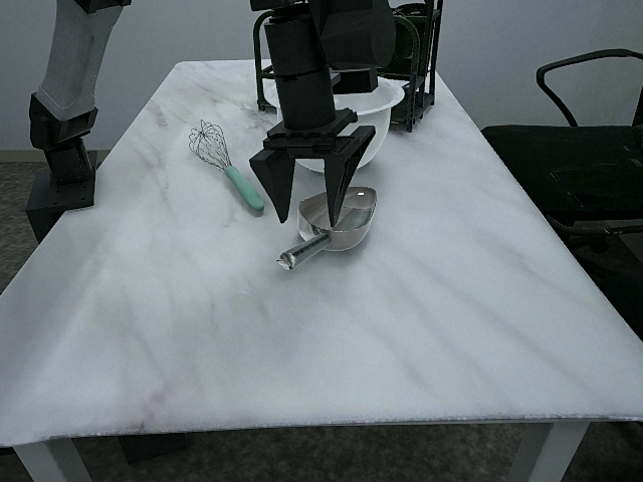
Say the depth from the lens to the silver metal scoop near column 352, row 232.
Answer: about 60.9 cm
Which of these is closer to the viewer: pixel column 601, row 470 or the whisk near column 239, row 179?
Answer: the whisk near column 239, row 179
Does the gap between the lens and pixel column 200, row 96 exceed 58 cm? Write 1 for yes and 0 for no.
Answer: 1
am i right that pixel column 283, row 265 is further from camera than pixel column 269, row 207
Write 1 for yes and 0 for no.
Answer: 0
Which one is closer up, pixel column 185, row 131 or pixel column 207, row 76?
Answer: pixel column 185, row 131
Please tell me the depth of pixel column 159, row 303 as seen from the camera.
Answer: about 56.0 cm
